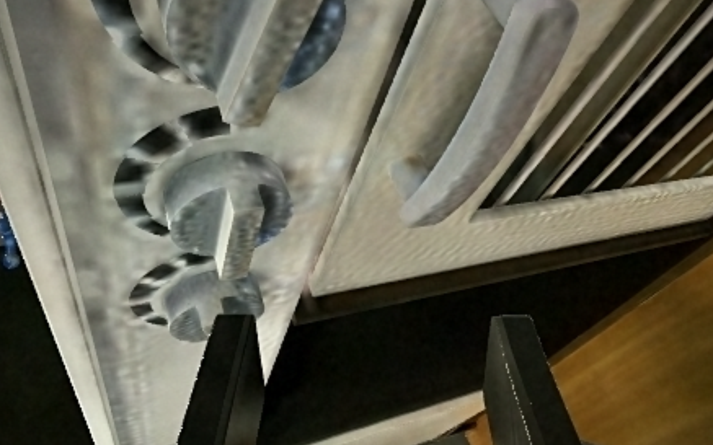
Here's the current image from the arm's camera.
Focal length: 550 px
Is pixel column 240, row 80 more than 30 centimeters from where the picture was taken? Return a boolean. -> False
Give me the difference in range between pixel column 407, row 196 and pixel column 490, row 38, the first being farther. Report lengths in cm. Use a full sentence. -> Relative to the camera, pixel column 407, row 196 is deeper than pixel column 490, row 38 by 3.4 centimeters.
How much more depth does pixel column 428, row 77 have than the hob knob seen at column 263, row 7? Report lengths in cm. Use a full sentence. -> The camera's distance to pixel column 428, row 77 is greater than its distance to the hob knob seen at column 263, row 7 by 6.6 centimeters.
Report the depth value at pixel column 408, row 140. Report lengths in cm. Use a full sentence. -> The camera sees pixel column 408, row 140 at a depth of 19.8 centimeters.
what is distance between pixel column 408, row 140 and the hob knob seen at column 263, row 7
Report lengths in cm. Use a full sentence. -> From pixel column 408, row 140 to the hob knob seen at column 263, row 7 it is 10.0 centimeters.
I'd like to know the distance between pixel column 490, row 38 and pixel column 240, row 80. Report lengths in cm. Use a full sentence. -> The 3D distance between pixel column 490, row 38 and pixel column 240, row 80 comes to 8.8 centimeters.
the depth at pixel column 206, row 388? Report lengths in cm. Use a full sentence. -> Pixel column 206, row 388 has a depth from the camera of 8.4 centimeters.
